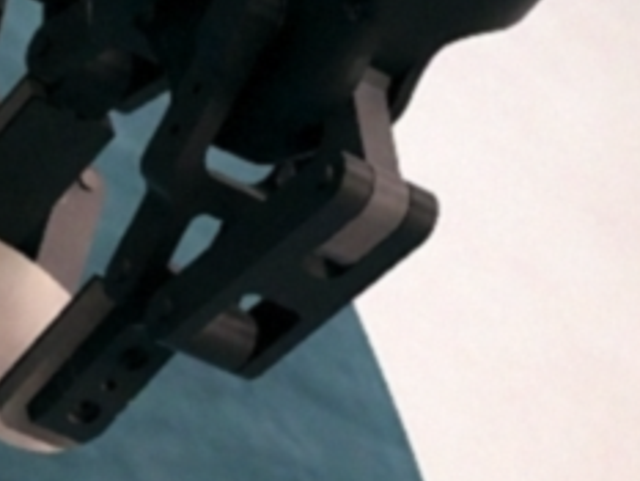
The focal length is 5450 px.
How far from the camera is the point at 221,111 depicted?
3.481 ft

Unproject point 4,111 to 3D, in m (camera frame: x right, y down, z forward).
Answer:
(-0.065, -0.027, 1.125)

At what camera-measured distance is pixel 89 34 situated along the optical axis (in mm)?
1109

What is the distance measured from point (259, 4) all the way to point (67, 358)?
0.08 meters

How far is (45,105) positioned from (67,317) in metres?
0.06

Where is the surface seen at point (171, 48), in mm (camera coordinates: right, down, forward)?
(-30, -38, 1086)

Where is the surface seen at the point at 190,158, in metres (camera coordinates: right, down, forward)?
(-0.025, -0.016, 1.062)

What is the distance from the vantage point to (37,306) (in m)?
1.13

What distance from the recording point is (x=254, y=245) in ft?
3.41

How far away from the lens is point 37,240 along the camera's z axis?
1217 mm

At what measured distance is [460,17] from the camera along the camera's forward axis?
3.433 ft

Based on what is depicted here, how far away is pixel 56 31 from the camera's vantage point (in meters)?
1.12

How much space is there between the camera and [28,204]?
113.8cm

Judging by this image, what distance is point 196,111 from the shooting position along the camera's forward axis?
1061mm
